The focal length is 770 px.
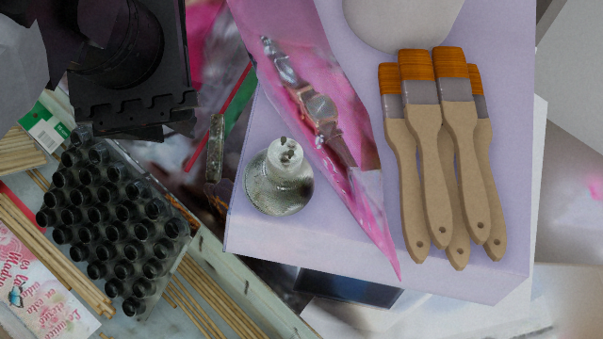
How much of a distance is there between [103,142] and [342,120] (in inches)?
7.88

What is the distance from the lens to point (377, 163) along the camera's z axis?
0.508 meters

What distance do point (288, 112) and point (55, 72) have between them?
0.221m

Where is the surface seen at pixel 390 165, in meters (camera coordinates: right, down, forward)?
(0.061, -0.003, 0.524)

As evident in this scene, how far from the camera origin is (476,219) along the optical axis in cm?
49.3

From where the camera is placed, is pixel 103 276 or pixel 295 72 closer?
pixel 295 72

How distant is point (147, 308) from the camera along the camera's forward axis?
62.0 centimetres

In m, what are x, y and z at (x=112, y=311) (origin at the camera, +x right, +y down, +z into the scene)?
(-0.152, 0.114, 0.617)

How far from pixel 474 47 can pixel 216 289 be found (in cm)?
28.4

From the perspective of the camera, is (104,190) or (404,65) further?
(104,190)

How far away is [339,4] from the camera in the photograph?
1.909 feet

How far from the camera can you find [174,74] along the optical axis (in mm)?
473

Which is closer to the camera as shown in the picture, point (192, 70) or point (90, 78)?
point (90, 78)

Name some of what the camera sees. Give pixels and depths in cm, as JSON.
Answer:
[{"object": "pink pouch", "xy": [301, 53], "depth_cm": 54.1}, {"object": "black rack", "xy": [153, 234], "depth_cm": 59.0}, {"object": "skewer", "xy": [249, 318], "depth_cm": 62.8}, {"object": "small paint brush", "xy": [415, 63], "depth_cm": 54.3}, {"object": "grey green tray", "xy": [241, 291], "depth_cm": 61.1}]

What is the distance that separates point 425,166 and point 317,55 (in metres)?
0.112

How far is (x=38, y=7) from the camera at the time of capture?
0.947ft

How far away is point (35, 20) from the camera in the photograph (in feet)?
0.953

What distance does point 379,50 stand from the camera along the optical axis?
0.565 meters
